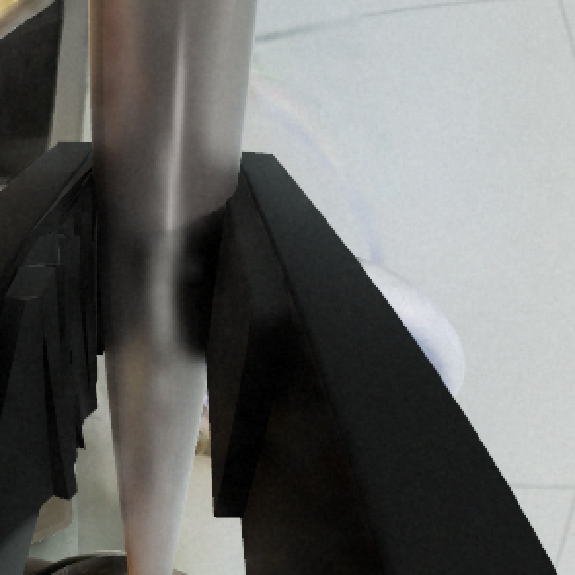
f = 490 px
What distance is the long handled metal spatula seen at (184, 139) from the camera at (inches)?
I'd estimate 1.8 inches.
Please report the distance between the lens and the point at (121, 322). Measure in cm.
It's 6.1 centimeters away.
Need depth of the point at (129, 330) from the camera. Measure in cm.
Maybe 6.1 centimeters.
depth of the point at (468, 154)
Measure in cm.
Its depth is about 36.9 centimeters.
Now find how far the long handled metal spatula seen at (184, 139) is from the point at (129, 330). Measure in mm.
It's about 28 millimeters.
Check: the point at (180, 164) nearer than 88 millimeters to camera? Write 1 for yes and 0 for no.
1
